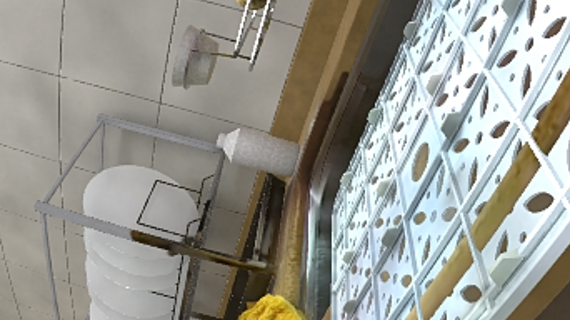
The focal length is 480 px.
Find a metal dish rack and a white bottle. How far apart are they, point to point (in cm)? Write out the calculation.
Metal dish rack: at (190, 250), depth ≈ 61.4 cm
White bottle: at (244, 147), depth ≈ 73.4 cm
Gap in the image plane ≈ 15.2 cm
Depth gap = 73.4 − 61.4 = 12.0 cm
Distance = √(gap in the image plane² + depth gap²) = √(15.2² + 12.0²) = 19.4 cm
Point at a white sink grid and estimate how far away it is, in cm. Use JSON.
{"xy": [432, 105], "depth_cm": 22.4}
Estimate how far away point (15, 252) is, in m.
1.044
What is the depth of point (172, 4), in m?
0.687
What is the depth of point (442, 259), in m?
0.171
